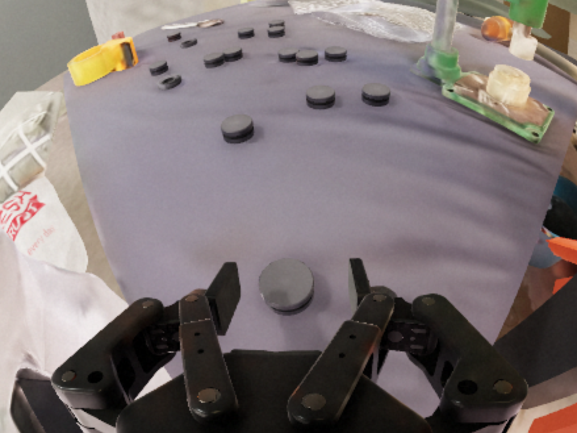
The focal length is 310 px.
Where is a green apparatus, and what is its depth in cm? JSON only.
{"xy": [526, 0], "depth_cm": 23.9}
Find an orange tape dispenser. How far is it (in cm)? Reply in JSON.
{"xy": [105, 55], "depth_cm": 48.1}
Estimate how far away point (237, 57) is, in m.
0.461
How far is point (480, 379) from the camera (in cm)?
6.6
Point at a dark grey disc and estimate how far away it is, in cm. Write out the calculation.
Pixel: (293, 295)
Opposite edges: (286, 257), (286, 315)
Size in the image = 315 - 257 = 58 px
Actual size ~ 3.6 cm
Distance from the camera = focal length * actual size / size in the image = 310 * 3.6 / 58 = 19.2 cm
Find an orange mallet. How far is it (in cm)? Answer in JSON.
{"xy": [555, 59], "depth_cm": 46.7}
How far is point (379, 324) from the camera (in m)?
0.098
